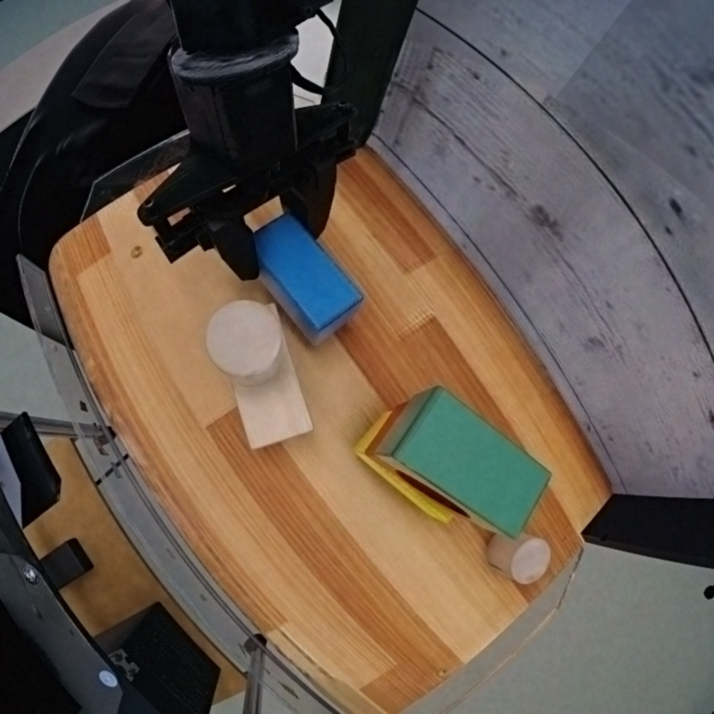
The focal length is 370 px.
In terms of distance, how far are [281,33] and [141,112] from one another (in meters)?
0.286

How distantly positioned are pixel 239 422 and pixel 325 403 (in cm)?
4.9

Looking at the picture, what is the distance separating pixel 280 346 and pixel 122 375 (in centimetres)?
12.2

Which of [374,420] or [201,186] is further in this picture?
[374,420]

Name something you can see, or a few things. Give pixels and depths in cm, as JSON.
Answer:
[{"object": "white wooden cylinder", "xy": [249, 340], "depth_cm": 12.7}, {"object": "blue block", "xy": [294, 272], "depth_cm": 16.7}]

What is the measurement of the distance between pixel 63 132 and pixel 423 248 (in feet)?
1.182

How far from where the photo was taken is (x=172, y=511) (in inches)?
6.82

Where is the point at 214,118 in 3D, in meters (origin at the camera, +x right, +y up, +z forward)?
(-0.046, 0.077, 0.096)

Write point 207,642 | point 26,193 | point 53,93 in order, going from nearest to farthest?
point 26,193 → point 53,93 → point 207,642

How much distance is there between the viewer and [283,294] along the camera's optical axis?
0.560ft

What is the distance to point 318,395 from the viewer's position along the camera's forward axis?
202 mm

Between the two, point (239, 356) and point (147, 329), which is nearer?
point (239, 356)

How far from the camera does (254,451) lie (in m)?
0.189

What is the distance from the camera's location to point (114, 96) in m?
0.233

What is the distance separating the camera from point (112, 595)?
1.407ft

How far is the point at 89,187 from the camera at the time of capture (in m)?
0.269

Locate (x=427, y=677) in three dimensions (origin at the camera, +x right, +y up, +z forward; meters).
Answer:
(0.045, -0.206, 0.172)

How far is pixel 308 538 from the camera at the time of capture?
184 mm
